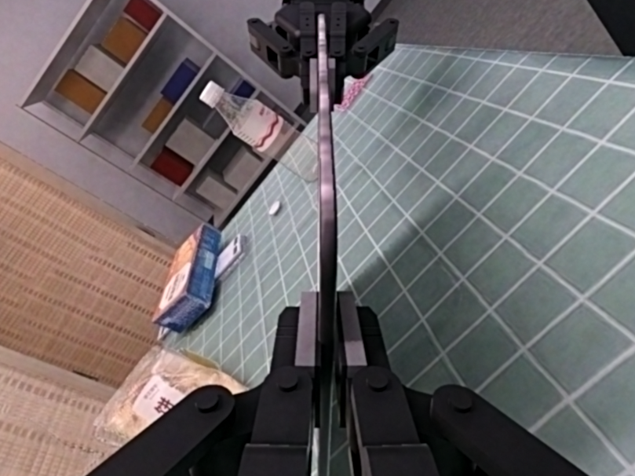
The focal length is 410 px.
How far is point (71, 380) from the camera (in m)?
0.626
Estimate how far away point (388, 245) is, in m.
0.427
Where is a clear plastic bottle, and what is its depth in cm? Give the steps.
Pixel: (287, 151)
Endpoints: (259, 150), (281, 117)
Apparent size = sqrt((281 - 259)^2 + (150 - 117)^2) = 40 px
Real size: about 6.2 cm
Distance = focal length * real size / apparent size = 410 * 6.2 / 40 = 63.5 cm
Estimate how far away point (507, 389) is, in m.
0.253
